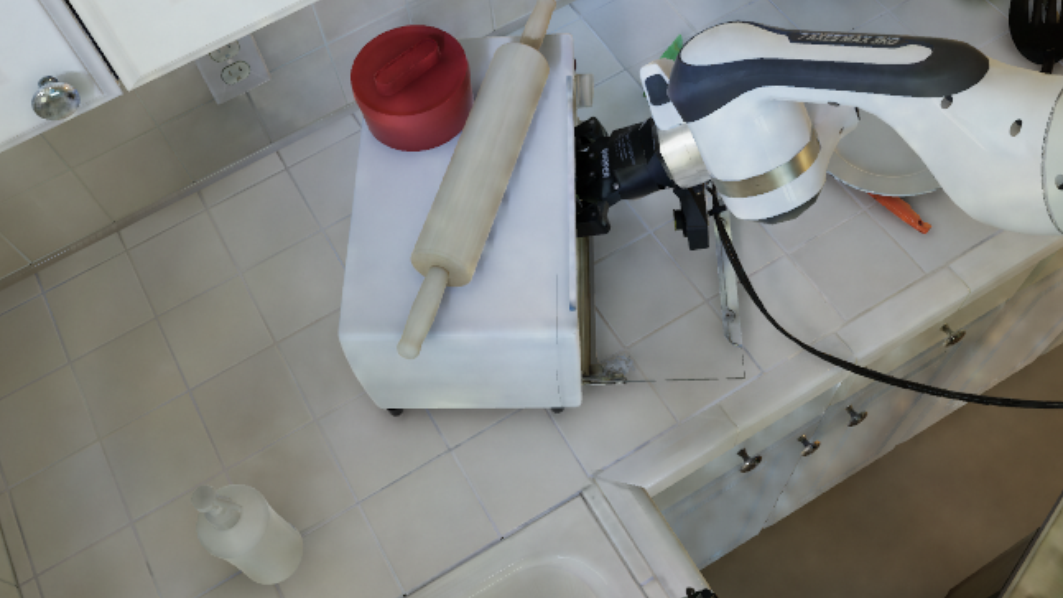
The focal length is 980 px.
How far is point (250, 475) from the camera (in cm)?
107.2
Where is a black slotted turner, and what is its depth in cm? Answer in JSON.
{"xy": [1039, 40], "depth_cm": 121.5}
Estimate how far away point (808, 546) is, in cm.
186.4
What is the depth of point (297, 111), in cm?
125.5
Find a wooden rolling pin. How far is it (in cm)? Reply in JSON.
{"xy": [489, 135], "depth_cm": 93.0}
